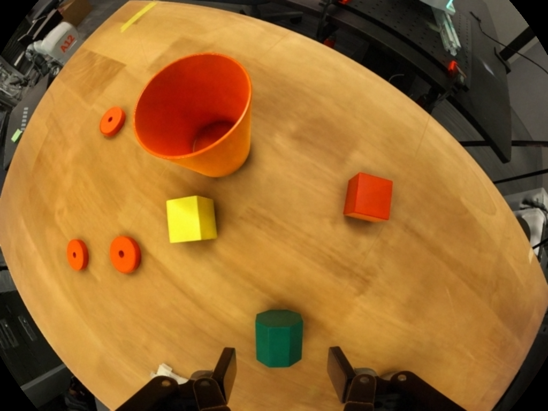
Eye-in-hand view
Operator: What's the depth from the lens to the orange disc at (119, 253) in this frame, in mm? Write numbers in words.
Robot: one hundred seventy millimetres
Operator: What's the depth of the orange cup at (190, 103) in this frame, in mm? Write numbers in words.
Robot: one hundred fifty-three millimetres
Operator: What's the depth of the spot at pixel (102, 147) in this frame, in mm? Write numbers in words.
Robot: one hundred ninety-two millimetres
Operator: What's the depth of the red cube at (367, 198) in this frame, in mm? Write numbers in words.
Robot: one hundred fifty-seven millimetres
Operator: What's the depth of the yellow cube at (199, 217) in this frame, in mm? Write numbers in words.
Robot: one hundred fifty-six millimetres
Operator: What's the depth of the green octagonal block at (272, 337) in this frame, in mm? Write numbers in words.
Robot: one hundred thirty-six millimetres
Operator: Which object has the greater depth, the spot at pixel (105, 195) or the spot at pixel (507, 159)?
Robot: the spot at pixel (507, 159)
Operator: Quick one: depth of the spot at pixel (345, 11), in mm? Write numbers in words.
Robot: two hundred forty-six millimetres
